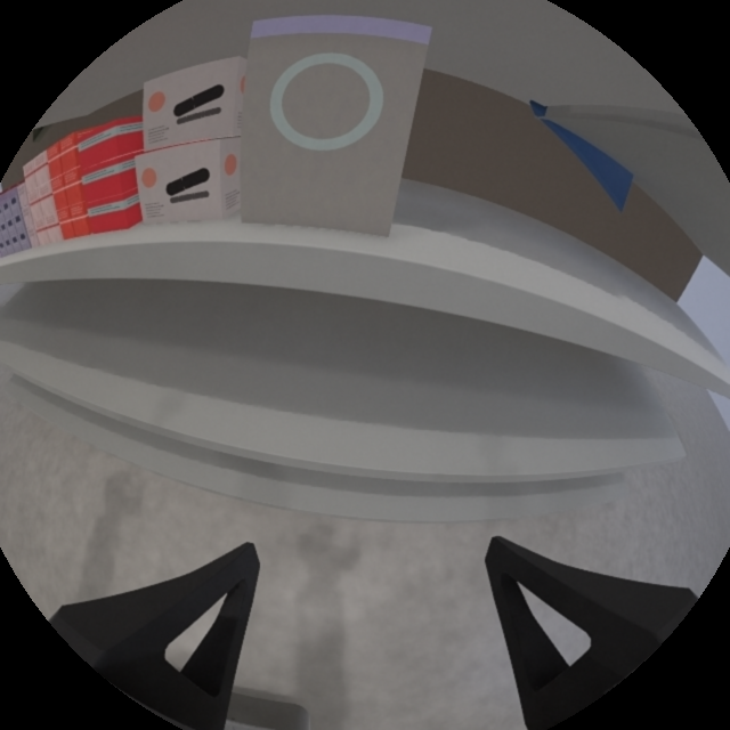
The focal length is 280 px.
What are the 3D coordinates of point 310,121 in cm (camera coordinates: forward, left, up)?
(14.9, 4.0, 17.9)

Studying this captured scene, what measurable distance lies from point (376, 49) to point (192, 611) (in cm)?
29.2

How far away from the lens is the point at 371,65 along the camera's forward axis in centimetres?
11.5

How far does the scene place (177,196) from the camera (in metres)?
0.192

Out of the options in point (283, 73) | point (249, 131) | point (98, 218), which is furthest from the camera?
point (98, 218)

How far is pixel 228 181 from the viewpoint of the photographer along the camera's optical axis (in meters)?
0.201

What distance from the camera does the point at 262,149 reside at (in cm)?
16.4

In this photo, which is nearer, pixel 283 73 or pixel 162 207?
pixel 283 73

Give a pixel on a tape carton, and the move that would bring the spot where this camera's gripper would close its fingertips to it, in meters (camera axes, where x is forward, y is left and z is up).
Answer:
[357, 74], offset (0.036, 0.008, 0.275)

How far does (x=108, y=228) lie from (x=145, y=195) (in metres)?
0.069

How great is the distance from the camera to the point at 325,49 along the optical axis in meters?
0.105

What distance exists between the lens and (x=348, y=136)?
0.158 m

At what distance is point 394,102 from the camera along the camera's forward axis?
0.136m

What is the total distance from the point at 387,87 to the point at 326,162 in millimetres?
76

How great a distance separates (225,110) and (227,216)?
0.106 metres

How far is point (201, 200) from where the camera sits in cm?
19.8

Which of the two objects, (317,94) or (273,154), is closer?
(317,94)

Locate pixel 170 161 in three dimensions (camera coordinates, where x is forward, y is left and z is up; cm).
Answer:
(16.6, 17.9, 18.7)
